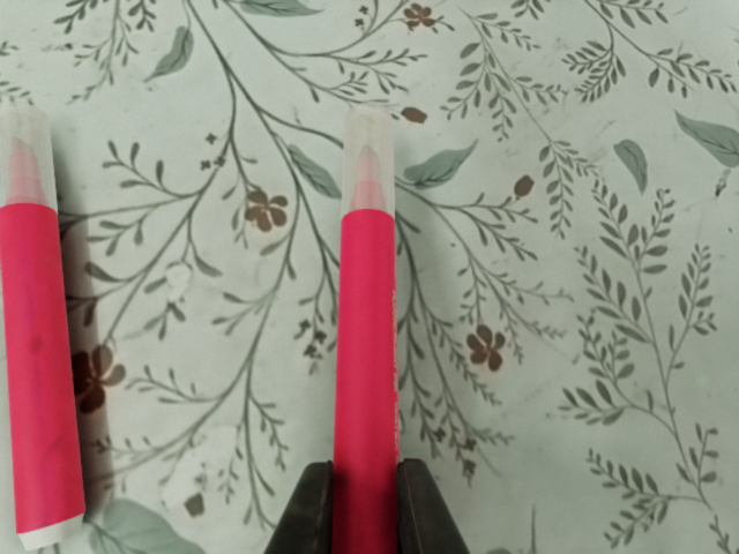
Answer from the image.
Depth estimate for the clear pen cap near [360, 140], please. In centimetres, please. 12.6 cm
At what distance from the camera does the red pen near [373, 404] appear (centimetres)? 9.8 cm
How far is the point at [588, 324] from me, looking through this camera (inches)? 6.2 in
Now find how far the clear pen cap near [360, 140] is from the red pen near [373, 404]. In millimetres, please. 73 mm
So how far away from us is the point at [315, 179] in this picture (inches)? 6.3 in
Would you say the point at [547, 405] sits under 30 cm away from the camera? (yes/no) yes
